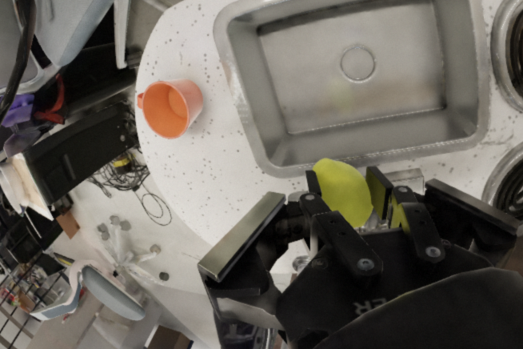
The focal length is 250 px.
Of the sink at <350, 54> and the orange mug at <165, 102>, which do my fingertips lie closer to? The sink
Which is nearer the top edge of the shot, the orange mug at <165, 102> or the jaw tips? The orange mug at <165, 102>
